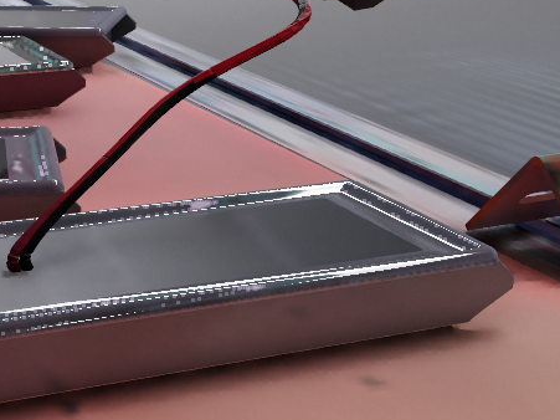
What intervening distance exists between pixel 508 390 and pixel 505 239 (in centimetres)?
9.0

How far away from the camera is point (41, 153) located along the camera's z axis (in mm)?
345

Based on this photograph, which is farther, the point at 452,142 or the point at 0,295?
the point at 452,142

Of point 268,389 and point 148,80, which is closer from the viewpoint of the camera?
point 268,389

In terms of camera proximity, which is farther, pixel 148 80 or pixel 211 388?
pixel 148 80

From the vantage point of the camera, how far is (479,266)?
273 mm

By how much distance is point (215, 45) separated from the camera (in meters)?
0.618

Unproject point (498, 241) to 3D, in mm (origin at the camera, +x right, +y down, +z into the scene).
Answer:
(50, 7, 334)

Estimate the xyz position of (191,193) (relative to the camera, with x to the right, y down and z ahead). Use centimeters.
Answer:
(-2.2, -0.4, 37.0)

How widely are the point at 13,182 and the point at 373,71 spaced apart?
0.873ft

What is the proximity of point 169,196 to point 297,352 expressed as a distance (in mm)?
109

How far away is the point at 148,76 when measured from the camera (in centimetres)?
52.3

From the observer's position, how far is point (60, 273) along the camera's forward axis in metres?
0.262

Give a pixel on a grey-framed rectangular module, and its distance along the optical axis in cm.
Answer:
[303, 259], 27.1 cm

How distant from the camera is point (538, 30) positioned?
660 mm

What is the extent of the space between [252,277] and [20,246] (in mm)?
42

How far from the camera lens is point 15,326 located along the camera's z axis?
9.25 inches

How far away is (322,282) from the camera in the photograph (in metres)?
0.258
